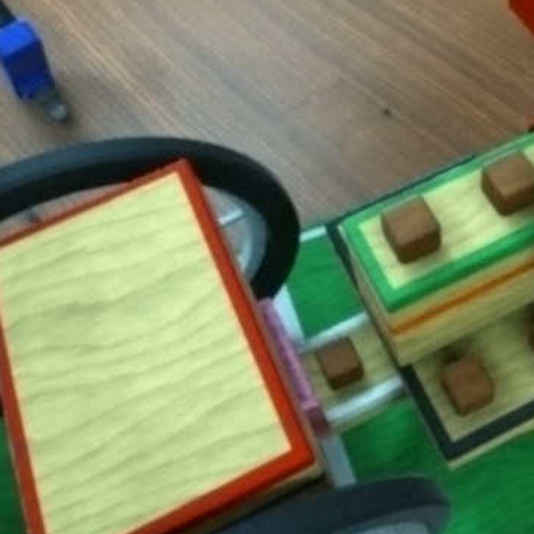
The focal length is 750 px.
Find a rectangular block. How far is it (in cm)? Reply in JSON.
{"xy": [149, 289], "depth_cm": 19.5}
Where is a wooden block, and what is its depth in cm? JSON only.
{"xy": [430, 333], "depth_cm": 23.2}
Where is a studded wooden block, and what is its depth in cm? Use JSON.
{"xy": [515, 351], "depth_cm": 24.3}
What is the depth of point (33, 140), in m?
0.41
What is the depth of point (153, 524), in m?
0.16
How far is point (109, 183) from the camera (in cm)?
22.2
